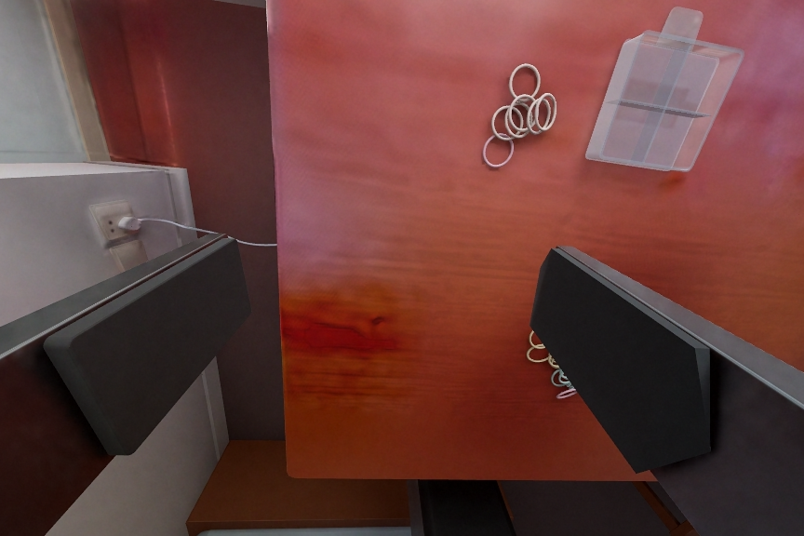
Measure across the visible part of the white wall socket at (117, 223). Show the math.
Physical size ≈ 7.8 cm
Edge pixels: (111, 202), (121, 237)
Size in the image = √((121 - 111)² + (237 - 202)²) = 36 px
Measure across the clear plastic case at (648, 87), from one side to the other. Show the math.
Physical size ≈ 7.1 cm
Edge pixels: (613, 71), (715, 118)
Size in the image = √((715 - 613)² + (118 - 71)²) = 112 px
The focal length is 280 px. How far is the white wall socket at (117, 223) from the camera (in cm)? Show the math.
Depth = focal length · physical size / size in the image = 280 · 7.8 / 36 = 60.7 cm
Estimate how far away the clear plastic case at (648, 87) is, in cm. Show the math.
Depth = focal length · physical size / size in the image = 280 · 7.1 / 112 = 17.8 cm
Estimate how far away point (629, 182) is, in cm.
19.7
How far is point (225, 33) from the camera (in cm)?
71.8
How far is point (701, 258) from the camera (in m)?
0.222
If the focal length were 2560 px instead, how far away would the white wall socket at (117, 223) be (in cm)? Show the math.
Depth = focal length · physical size / size in the image = 2560 · 7.8 / 36 = 554.7 cm
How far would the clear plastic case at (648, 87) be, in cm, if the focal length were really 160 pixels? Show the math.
Depth = focal length · physical size / size in the image = 160 · 7.1 / 112 = 10.1 cm
